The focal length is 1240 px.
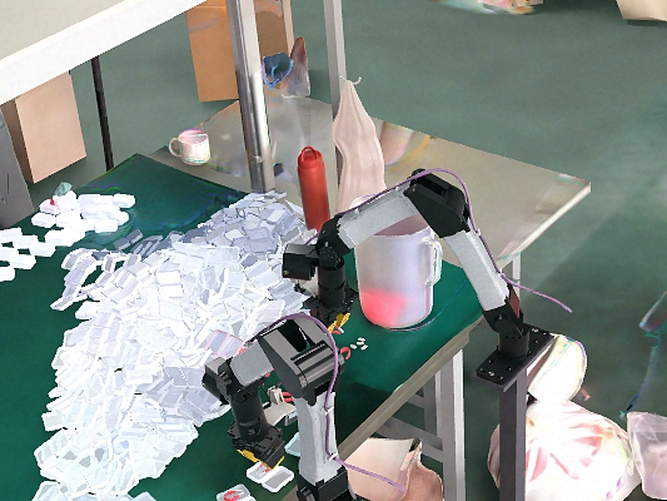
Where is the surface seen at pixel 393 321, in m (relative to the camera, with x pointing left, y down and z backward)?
(-0.133, 0.156, -2.730)

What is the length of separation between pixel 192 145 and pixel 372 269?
41.51 inches

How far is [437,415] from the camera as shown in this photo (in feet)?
11.05

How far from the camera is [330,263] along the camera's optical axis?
2.51 metres

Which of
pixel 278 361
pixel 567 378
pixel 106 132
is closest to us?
pixel 278 361

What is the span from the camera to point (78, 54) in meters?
2.21

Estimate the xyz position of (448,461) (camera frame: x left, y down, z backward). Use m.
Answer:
(-0.297, 0.544, -3.185)

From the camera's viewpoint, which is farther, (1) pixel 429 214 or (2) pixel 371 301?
(2) pixel 371 301

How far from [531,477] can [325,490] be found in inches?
42.63

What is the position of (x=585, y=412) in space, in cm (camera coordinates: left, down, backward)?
(-66.5, 42.8, -326.3)

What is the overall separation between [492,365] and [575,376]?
29.27 inches

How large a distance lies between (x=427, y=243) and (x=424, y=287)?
0.12 m

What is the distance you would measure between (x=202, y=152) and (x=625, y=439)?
141.8 cm

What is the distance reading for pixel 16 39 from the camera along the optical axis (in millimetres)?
2142

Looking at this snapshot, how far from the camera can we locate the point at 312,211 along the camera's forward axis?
3054mm

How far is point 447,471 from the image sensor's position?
3209 mm

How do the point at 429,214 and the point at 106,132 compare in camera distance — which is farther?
the point at 106,132

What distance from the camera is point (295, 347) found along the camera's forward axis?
2.06 metres

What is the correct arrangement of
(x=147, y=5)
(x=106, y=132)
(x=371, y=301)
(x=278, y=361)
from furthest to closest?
(x=106, y=132) > (x=371, y=301) > (x=147, y=5) > (x=278, y=361)

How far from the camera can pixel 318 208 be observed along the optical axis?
120.11 inches

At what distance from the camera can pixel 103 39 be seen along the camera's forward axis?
2243mm

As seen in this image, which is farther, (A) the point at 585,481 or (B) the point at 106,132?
(B) the point at 106,132

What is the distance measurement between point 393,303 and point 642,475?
817mm
